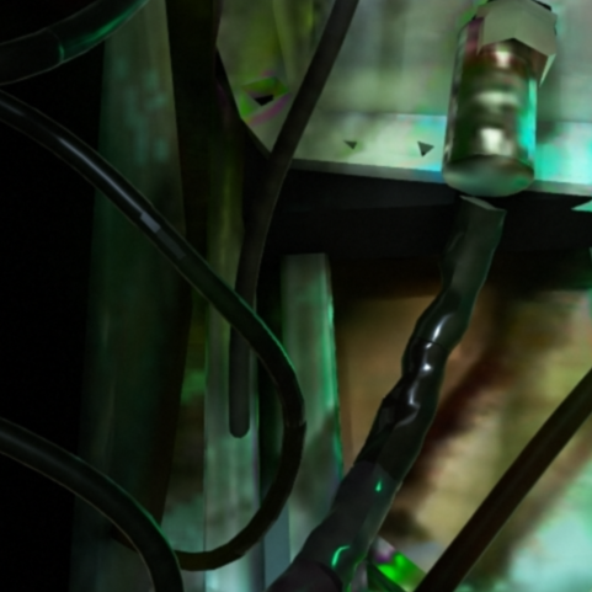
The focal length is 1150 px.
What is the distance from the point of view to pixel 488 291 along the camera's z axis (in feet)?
1.279

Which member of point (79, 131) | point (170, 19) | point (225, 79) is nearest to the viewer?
point (79, 131)

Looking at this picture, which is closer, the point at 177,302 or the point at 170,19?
the point at 177,302

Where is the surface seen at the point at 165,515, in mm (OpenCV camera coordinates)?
(-40, 66, 350)

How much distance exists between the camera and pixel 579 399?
0.305 m

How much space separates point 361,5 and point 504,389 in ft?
0.423

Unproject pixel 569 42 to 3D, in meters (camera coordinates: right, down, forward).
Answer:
(0.076, -0.071, 0.320)

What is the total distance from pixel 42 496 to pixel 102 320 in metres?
0.037

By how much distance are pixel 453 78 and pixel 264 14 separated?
9.6 centimetres

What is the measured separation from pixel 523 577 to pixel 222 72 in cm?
18.4

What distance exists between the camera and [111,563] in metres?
0.267

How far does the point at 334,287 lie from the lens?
1.298 ft

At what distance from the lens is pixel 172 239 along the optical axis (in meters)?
0.150

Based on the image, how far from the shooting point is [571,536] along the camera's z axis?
0.335 m

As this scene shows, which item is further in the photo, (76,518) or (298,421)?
(76,518)

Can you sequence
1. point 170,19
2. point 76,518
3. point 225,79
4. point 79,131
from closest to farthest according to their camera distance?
point 79,131 < point 76,518 < point 225,79 < point 170,19

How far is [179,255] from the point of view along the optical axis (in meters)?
0.150

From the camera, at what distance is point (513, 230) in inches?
13.69

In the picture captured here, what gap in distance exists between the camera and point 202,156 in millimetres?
437

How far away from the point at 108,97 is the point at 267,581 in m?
0.144

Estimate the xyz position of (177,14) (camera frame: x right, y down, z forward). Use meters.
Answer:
(-0.050, -0.119, 0.487)

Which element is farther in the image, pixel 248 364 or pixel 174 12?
pixel 174 12

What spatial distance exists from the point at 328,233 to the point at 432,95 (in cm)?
5.2
